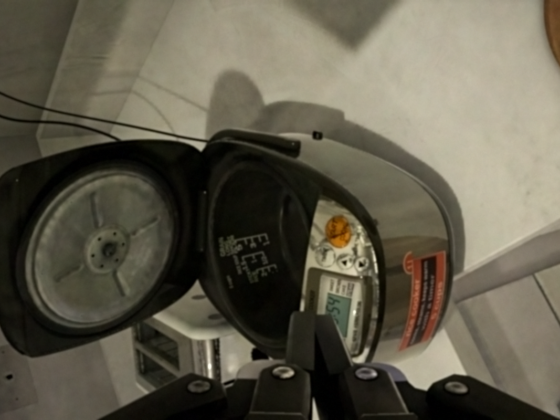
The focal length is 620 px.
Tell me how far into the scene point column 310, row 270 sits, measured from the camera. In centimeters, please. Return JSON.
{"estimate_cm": 56.9}
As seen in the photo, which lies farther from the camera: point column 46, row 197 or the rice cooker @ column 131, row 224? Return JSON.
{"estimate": "rice cooker @ column 131, row 224"}
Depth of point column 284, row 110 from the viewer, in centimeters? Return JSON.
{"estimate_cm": 86.9}
